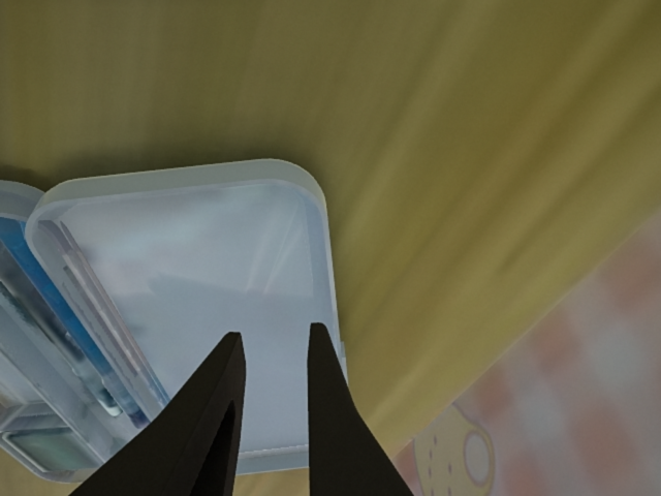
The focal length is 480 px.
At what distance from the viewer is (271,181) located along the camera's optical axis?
14.1 cm

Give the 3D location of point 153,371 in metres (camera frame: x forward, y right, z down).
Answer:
(0.220, -0.081, 0.057)

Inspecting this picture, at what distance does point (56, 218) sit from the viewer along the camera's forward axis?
0.156 meters

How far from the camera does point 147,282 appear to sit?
7.11 inches

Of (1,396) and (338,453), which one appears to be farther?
(1,396)

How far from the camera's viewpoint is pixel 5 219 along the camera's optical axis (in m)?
0.159

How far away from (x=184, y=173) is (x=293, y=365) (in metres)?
0.115

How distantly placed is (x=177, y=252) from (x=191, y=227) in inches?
0.53

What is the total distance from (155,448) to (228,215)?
99mm

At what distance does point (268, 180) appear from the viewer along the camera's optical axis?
14.1 centimetres

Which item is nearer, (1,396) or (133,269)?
(133,269)

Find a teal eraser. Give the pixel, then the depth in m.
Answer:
[33,445], 0.250 m

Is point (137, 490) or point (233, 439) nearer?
point (137, 490)

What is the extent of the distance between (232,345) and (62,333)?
13.3 cm

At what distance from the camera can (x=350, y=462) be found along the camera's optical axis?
0.065 m

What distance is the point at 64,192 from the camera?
143 millimetres

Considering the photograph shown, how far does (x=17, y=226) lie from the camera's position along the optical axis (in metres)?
0.162

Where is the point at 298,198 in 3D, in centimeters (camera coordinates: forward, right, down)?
(15.9, -1.0, -1.6)
